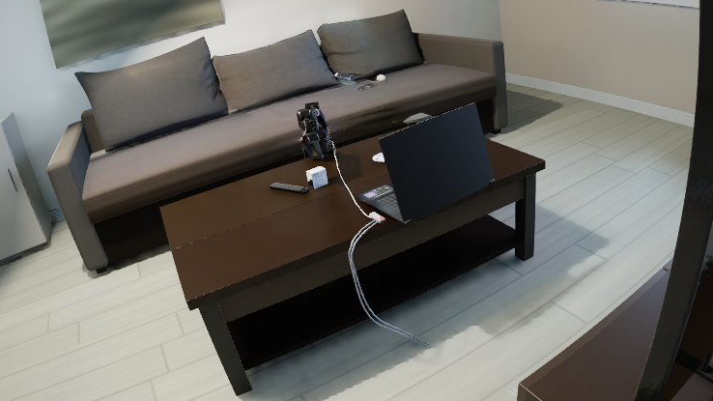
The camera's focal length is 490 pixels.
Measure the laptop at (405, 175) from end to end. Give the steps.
Real size ≈ 43.0 cm
Edges: (356, 196), (485, 144)
Apparent size = √((485 - 356)² + (196 - 144)²) = 139 px
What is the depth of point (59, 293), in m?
2.03
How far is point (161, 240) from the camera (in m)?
2.22
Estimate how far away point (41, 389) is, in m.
1.43
